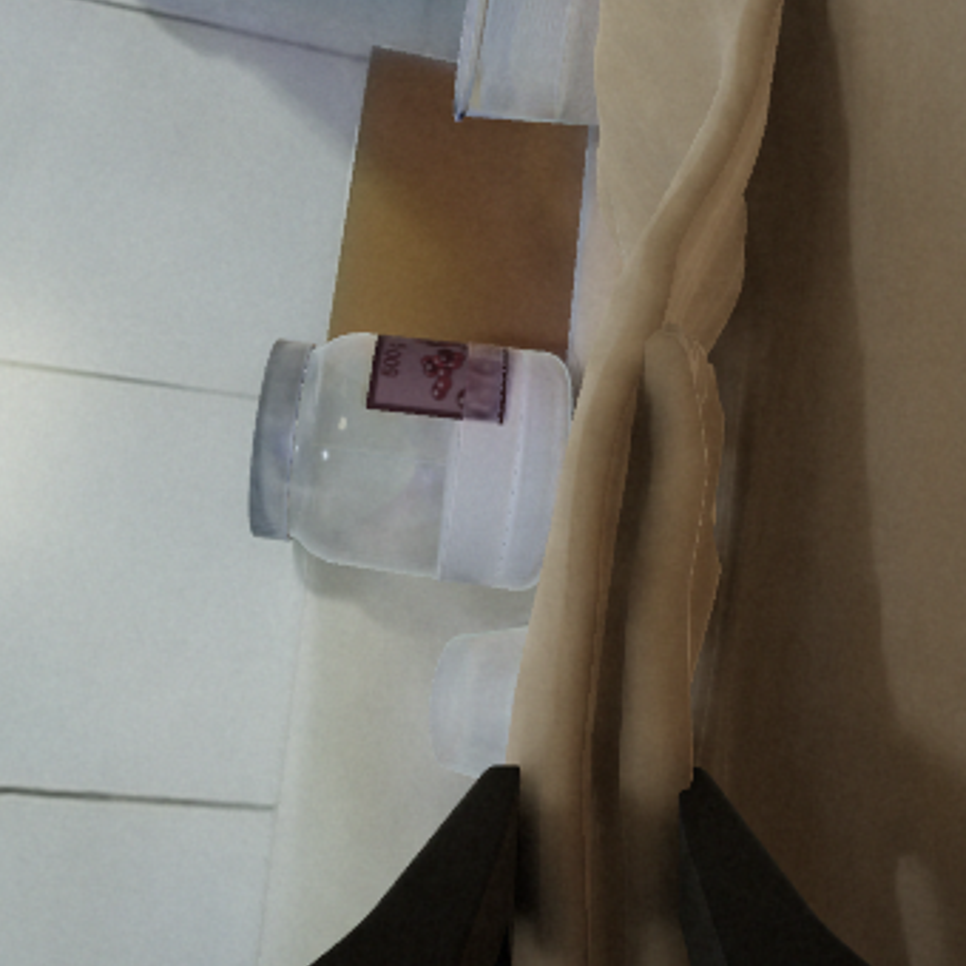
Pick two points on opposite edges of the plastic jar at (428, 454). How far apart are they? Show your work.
Actual size: about 13.2 cm
Edge pixels: (412, 573), (445, 341)
Size in pixels = sqrt((445 - 412)^2 + (573 - 341)^2) = 234 px
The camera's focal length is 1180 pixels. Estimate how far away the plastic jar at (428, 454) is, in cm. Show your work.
Depth = focal length * actual size / size in pixels = 1180 * 13.2 / 234 = 66.6 cm
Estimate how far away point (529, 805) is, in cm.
10.5
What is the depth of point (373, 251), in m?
0.776
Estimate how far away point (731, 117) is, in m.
0.167
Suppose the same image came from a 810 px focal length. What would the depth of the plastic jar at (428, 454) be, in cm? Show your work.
Depth = focal length * actual size / size in pixels = 810 * 13.2 / 234 = 45.7 cm
